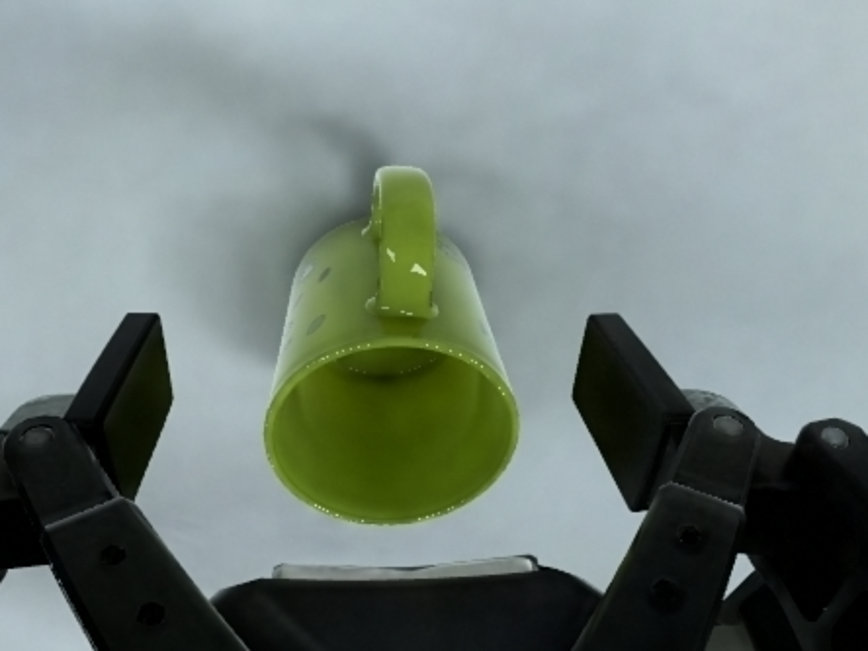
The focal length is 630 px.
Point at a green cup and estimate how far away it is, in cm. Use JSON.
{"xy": [438, 395], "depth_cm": 26.5}
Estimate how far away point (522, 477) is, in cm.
33.6
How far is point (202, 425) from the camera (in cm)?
32.2
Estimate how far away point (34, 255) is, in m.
0.279
